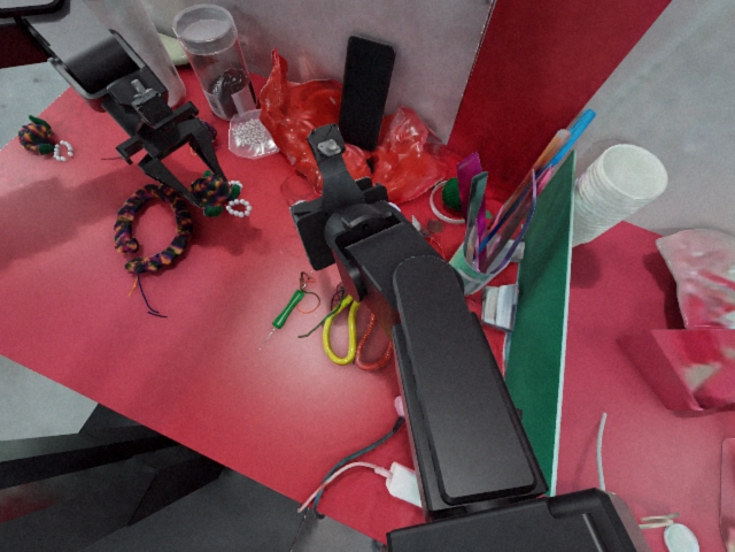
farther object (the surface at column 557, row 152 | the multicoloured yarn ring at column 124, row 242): the multicoloured yarn ring at column 124, row 242
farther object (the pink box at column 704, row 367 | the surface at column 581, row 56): the pink box at column 704, row 367
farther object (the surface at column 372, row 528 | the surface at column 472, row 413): the surface at column 372, row 528
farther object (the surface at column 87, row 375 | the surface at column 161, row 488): the surface at column 161, row 488
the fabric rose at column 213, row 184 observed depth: 43.3 centimeters
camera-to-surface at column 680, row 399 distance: 43.8 centimeters
